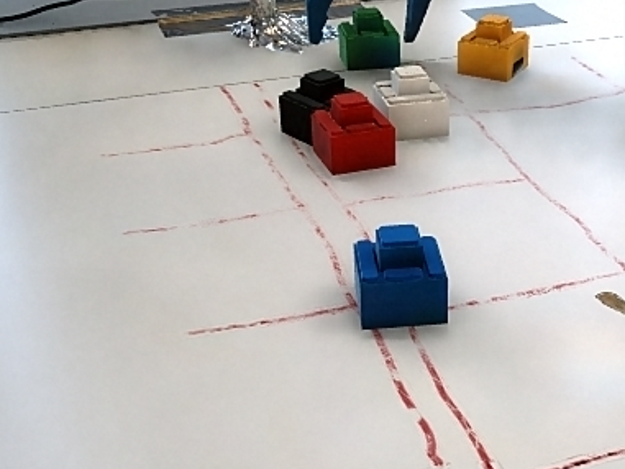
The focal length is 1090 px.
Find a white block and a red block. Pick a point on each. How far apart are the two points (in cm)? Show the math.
White block: at (422, 100), depth ≈ 54.4 cm
Red block: at (346, 122), depth ≈ 51.2 cm
Difference in the image plane ≈ 3.8 cm
Depth difference = 54.4 − 51.2 = 3.2 cm
Distance = √(difference in the image plane² + depth difference²) = √(3.8² + 3.2²) = 5.0 cm
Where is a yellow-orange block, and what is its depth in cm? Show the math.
Position in the image: (478, 48)
Edge pixels: (457, 45), (528, 50)
Span in the image = √((528 − 457)² + (50 − 45)²) = 71 px
Physical span ≈ 4.3 cm
Distance from the camera = focal length × physical span / span in the image = 1090 × 4.3 / 71 = 66.0 cm
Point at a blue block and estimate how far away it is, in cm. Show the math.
Position in the image: (394, 263)
Edge pixels: (396, 224), (404, 326)
Span in the image = √((404 − 396)² + (326 − 224)²) = 102 px
Physical span ≈ 3.7 cm
Distance from the camera = focal length × physical span / span in the image = 1090 × 3.7 / 102 = 39.5 cm
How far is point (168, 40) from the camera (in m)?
0.69
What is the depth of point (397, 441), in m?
0.34
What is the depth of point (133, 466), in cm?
33.1
